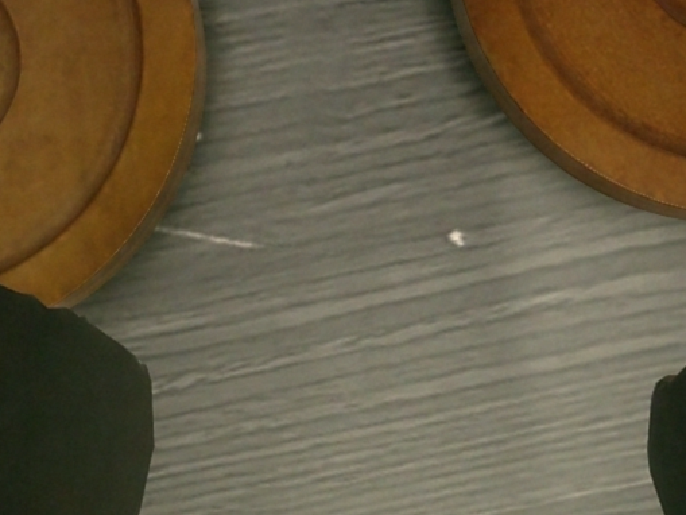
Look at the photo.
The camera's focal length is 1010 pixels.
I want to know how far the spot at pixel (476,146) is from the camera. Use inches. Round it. 8
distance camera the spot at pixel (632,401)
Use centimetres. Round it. 20
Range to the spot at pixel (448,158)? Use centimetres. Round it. 20
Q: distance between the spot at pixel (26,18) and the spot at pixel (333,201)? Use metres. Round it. 0.07
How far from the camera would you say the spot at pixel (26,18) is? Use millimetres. 193
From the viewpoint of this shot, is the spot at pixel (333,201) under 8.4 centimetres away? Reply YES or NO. NO
